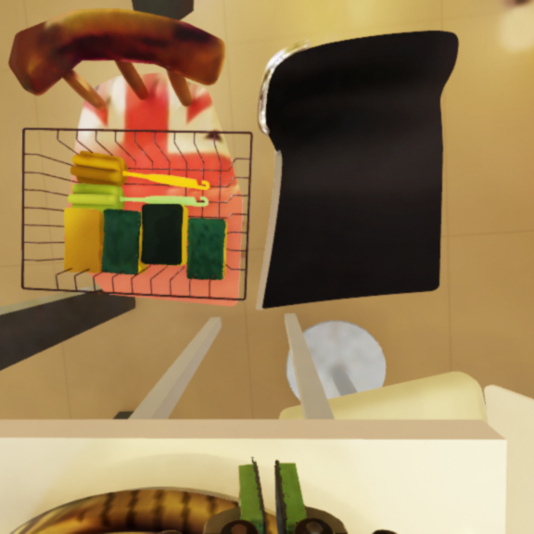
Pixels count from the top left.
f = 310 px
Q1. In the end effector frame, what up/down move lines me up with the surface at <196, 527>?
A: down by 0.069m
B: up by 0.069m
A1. A

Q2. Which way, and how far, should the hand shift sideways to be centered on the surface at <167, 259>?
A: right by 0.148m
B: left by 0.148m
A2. B

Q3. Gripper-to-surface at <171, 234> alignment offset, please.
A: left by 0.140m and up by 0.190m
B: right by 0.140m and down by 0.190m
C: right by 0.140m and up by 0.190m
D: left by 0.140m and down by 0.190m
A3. A

